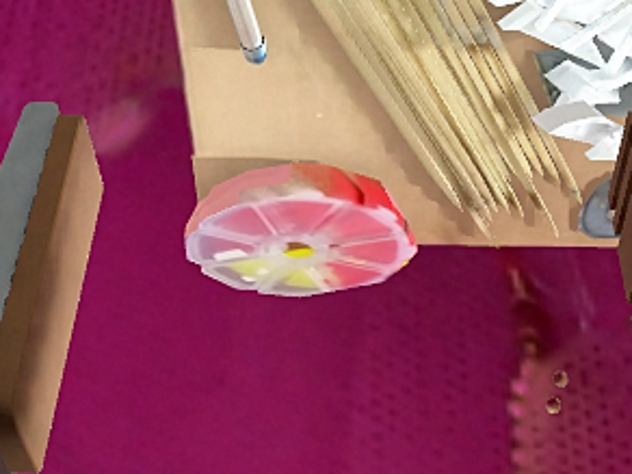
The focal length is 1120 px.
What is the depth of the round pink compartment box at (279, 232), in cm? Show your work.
True span ~ 10.4 cm
Opposite edges: (186, 248), (402, 212)
Span in the image = sqrt((402 - 186)**2 + (248 - 212)**2) = 219 px
Distance from the camera = focal length * true span / span in the image = 1120 * 10.4 / 219 = 53.2 cm
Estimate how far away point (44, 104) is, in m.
0.13
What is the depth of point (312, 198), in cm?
48.3
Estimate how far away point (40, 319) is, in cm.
11.5
